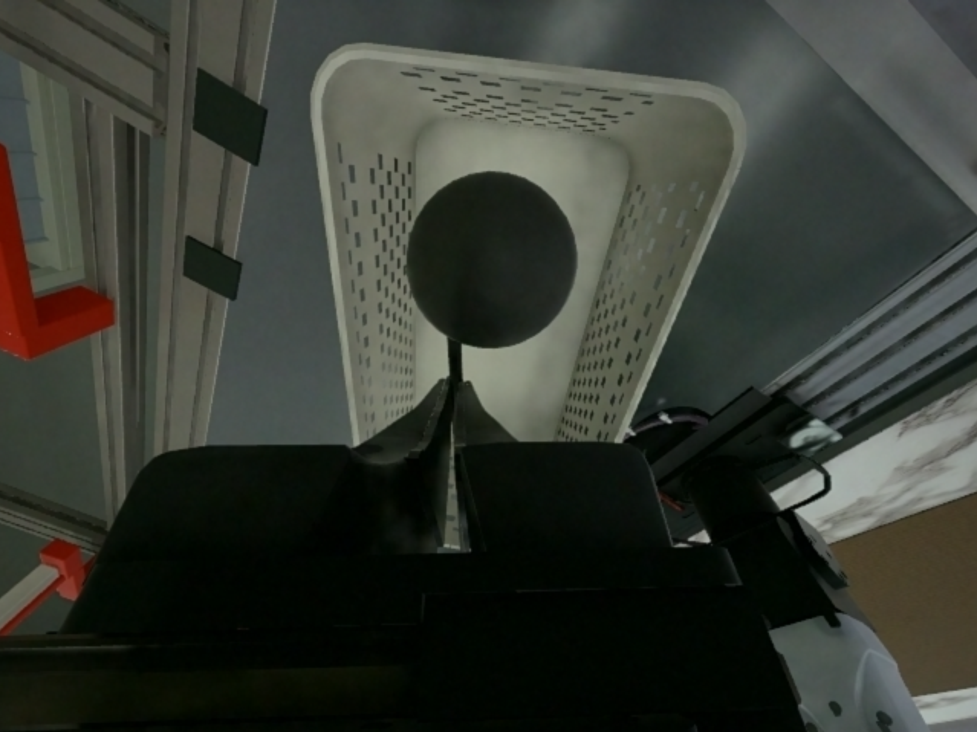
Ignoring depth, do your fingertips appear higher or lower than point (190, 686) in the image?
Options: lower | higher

higher

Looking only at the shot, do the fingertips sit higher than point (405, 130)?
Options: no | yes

no

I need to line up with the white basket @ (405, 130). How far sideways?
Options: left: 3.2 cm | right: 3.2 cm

left: 3.2 cm

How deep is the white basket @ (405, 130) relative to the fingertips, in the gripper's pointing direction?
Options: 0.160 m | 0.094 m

0.160 m

